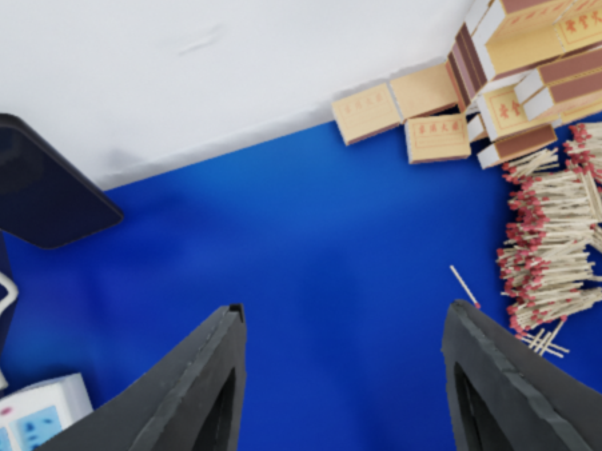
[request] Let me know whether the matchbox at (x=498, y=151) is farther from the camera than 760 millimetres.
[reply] no
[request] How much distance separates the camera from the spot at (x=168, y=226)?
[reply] The estimated depth of the spot at (x=168, y=226) from the camera is 369 millimetres.
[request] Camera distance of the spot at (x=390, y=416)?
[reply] The spot at (x=390, y=416) appears at a camera distance of 345 millimetres.
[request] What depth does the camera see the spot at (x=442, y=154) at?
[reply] The estimated depth of the spot at (x=442, y=154) from the camera is 345 millimetres.
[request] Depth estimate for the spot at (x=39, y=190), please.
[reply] The z-distance from the camera to the spot at (x=39, y=190) is 293 millimetres.
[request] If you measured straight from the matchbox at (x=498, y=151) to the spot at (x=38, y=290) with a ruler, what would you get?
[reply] The Euclidean distance from the matchbox at (x=498, y=151) to the spot at (x=38, y=290) measures 396 millimetres.
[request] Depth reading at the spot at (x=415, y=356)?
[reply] The picture puts the spot at (x=415, y=356) at a depth of 348 millimetres.
